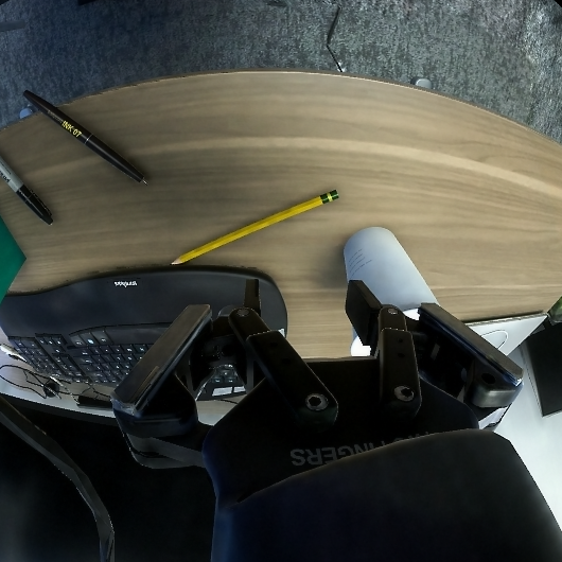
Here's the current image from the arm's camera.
* **end effector tip to the yellow pencil seen at <250, 229> distance:** 0.106 metres
* **gripper advance to level with the black pen seen at <81, 132>:** 0.053 metres
* **lateral move to align with the black pen seen at <81, 132>:** left 0.160 metres
* **pixel <425, 100> lateral side relative to the gripper:** right
* **pixel <222, 217> position wrt fingertips:** left 0.057 metres, up 0.023 metres and forward 0.104 metres
